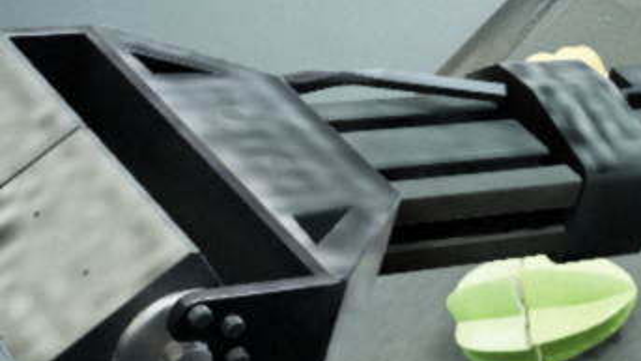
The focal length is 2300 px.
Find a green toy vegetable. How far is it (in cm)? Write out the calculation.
Position in the image: (554, 300)
Edges: (529, 313), (637, 292)
Size in pixels = sqrt((637 - 529)^2 + (313 - 292)^2) = 110 px
True size ≈ 4.6 cm
Depth = focal length * true size / size in pixels = 2300 * 4.6 / 110 = 96.2 cm
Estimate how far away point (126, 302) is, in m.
0.412
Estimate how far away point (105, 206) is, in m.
0.426
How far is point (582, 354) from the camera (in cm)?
96.9
